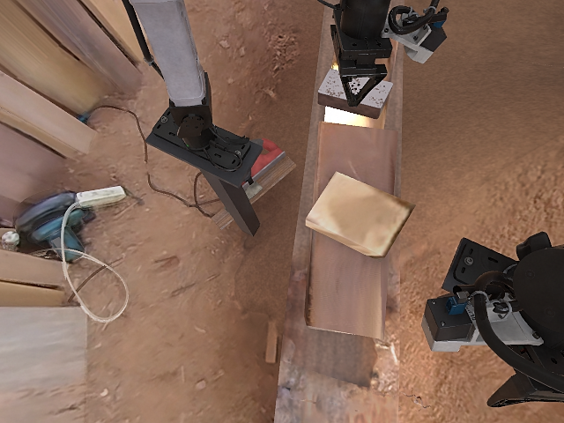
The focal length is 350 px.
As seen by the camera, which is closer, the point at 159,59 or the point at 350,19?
the point at 350,19

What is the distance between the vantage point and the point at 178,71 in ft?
1.589

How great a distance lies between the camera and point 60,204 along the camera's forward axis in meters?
1.234

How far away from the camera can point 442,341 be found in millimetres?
313

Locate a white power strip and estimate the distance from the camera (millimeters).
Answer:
[105,198], 1249 millimeters

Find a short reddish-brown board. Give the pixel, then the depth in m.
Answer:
(358, 303), 0.532 m

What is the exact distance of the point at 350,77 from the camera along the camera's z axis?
46.8 cm

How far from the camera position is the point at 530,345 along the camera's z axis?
0.303 metres

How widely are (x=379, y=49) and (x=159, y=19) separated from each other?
0.267 meters

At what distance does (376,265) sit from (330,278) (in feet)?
0.251

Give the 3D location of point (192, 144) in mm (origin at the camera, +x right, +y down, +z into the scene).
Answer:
(-168, -127, 652)

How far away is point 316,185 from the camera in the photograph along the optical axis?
604 mm

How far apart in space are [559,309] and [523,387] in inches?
4.62

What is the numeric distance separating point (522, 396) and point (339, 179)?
0.359 meters

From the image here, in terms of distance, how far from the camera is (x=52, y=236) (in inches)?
47.55

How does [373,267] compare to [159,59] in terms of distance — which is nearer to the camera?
[159,59]

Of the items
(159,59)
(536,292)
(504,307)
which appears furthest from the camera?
(159,59)

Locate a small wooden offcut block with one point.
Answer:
(345,223)

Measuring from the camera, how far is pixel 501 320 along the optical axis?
315 mm

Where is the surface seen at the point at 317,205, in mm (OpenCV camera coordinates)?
(57, -9, 555)
